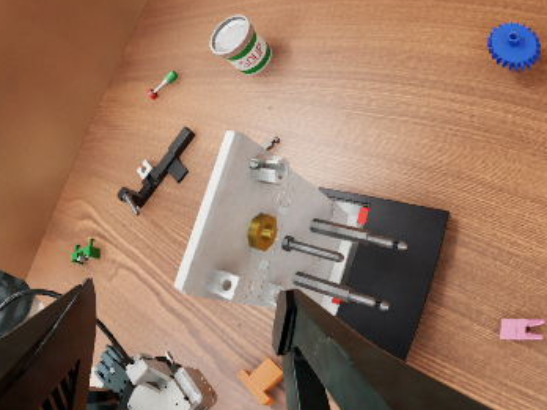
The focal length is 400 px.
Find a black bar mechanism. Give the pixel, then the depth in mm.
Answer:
[162, 168], 636 mm

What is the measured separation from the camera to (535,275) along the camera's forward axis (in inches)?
13.51

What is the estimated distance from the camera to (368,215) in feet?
1.422

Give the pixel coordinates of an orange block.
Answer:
(263,373)

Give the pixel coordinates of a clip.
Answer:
(510, 327)

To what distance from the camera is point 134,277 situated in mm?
617

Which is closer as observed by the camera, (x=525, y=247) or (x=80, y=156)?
(x=525, y=247)

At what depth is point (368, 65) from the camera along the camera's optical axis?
0.507 m

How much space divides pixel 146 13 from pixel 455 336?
903 mm

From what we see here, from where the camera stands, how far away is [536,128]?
0.376 metres

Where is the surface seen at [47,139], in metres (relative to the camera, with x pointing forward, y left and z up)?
(0.755, 0.480, 0.143)

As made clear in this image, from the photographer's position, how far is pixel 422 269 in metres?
0.388

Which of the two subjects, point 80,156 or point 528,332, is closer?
point 528,332

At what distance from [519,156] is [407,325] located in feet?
0.699

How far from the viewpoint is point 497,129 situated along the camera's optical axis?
1.313 feet

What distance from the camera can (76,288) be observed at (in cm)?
8.3

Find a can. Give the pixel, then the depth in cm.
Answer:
(255, 52), 57.1 cm

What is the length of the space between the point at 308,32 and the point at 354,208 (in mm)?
291

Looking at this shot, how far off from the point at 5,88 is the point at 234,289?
0.697 m

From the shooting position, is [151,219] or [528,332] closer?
[528,332]

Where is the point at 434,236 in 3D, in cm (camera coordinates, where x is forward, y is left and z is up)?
(39.0, -16.6, -3.2)
